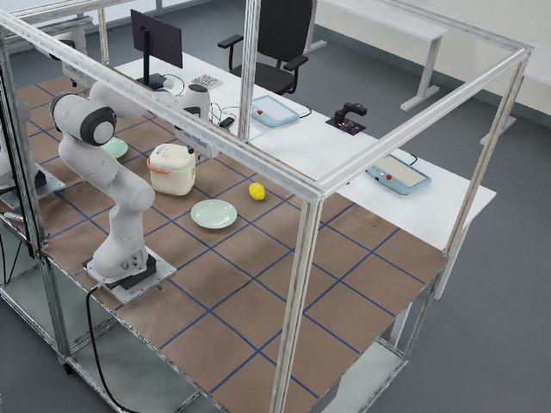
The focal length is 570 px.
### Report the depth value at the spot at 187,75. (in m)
3.73

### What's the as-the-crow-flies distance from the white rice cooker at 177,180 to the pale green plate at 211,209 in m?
0.20

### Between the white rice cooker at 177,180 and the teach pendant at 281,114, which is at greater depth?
teach pendant

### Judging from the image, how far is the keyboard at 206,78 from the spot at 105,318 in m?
1.65

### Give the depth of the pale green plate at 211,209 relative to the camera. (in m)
2.52

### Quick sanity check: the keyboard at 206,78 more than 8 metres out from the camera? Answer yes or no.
No

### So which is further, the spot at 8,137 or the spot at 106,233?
spot at 106,233

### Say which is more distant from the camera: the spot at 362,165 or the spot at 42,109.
spot at 42,109

